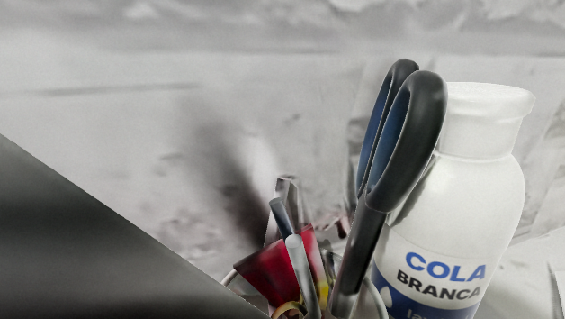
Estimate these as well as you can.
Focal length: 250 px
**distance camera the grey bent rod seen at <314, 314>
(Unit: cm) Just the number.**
9.7

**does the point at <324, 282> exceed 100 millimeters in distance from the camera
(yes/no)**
Yes.

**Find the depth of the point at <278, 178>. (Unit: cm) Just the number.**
13.7

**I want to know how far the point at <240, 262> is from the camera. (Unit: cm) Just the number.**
12.4

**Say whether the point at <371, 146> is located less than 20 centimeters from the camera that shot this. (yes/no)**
Yes.

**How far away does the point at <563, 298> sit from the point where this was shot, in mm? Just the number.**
189

